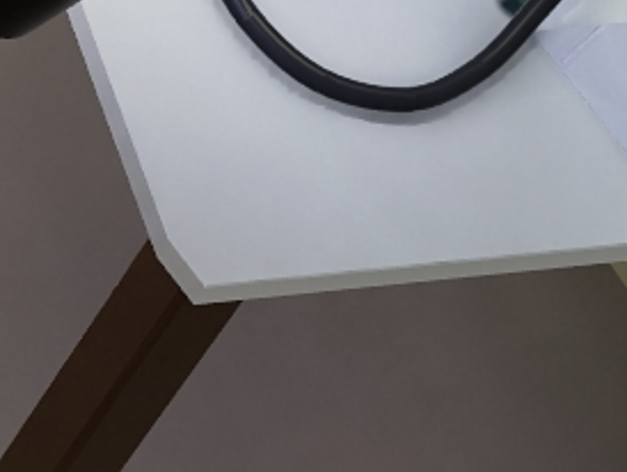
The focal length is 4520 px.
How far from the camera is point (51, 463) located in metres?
2.413

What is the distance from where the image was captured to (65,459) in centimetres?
240.0

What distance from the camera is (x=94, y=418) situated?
2.362 m

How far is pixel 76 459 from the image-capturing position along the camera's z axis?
2.397 meters

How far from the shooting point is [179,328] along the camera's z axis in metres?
2.286

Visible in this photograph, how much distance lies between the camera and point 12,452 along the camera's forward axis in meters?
2.456

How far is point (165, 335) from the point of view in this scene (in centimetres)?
228.8
